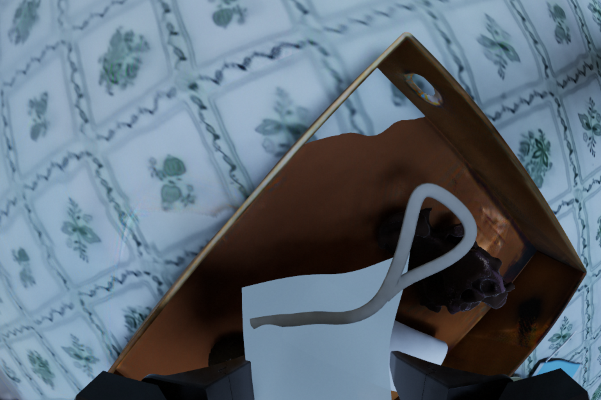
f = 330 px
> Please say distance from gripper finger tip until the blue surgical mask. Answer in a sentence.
The gap from the gripper tips to the blue surgical mask is around 29.1 cm.
